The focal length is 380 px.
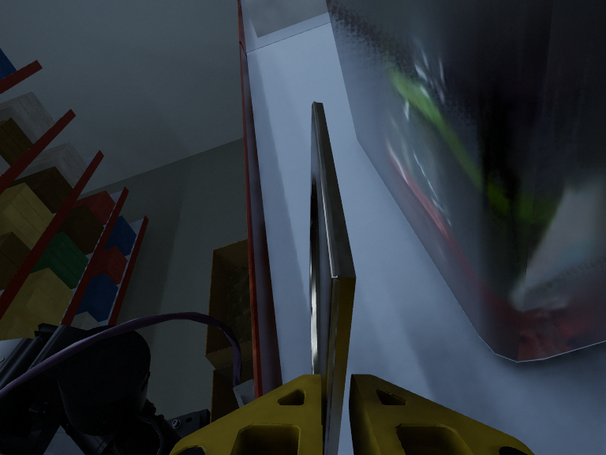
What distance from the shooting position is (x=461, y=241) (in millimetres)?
165

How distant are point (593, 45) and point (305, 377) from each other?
0.102 meters

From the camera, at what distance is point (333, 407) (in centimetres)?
8.0

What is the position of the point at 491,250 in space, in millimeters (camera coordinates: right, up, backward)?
(70, -8, -140)

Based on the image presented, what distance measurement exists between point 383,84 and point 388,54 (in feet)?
0.089

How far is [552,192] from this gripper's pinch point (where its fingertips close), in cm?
8.6

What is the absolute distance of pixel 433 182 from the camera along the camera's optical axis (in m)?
0.177

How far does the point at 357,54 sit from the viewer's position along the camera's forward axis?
0.821ft

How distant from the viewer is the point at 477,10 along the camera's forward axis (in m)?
0.097

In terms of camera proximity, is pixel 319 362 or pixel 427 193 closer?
pixel 319 362

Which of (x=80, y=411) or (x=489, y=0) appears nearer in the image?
(x=489, y=0)

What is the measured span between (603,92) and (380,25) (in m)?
0.112

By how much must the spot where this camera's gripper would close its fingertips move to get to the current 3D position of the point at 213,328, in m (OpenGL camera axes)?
(-0.374, -0.370, -1.450)

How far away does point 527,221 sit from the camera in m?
0.121

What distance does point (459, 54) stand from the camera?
0.370 ft

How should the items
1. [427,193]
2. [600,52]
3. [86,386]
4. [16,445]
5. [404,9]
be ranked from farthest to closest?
[16,445] → [86,386] → [427,193] → [404,9] → [600,52]

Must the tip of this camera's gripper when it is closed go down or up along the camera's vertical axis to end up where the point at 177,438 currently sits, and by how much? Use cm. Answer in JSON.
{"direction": "down", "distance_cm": 13.2}

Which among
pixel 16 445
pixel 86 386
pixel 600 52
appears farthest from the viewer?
pixel 16 445

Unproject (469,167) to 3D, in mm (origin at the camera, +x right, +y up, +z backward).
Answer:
(58, 21, -131)

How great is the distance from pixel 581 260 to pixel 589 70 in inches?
2.74

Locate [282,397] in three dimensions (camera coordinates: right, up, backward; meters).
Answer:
(-0.004, -0.036, -0.079)

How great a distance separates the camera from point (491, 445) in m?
0.064

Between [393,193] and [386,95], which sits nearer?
[386,95]

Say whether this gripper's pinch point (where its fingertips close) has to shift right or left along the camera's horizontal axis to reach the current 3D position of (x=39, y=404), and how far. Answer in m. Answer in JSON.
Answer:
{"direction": "left", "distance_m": 0.196}

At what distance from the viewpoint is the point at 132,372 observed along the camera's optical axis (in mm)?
258

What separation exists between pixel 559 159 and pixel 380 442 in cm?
9.1
